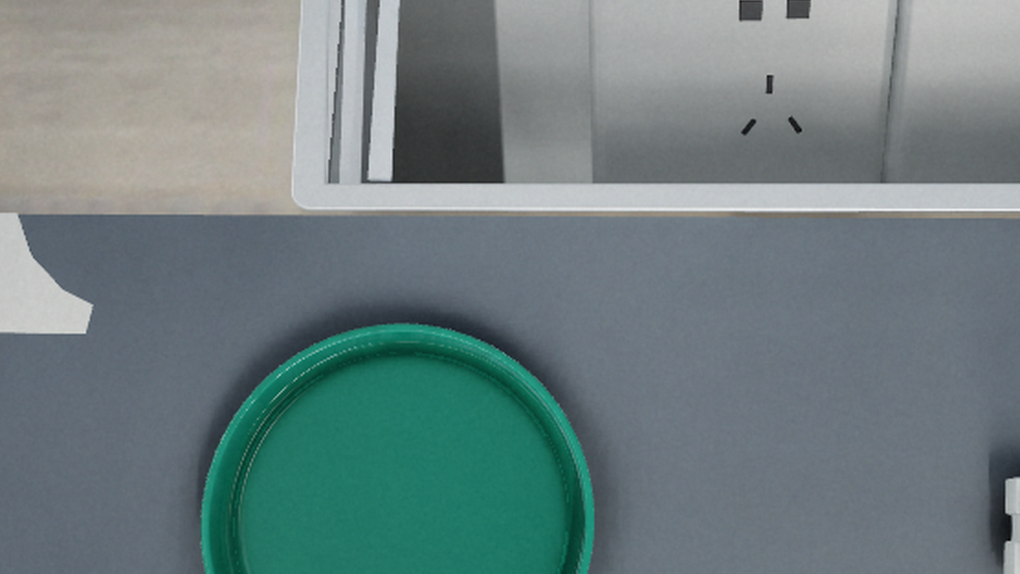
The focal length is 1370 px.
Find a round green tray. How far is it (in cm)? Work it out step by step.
Pixel: (432, 461)
Edges: (199, 524), (594, 524)
Apparent size = 594 − 199 = 395 px
Actual size ≈ 9.2 cm
Depth = focal length × actual size ÷ apparent size = 1370 × 9.2 ÷ 395 = 31.9 cm
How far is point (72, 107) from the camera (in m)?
0.35
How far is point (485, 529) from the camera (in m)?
0.32
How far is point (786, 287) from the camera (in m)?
0.33
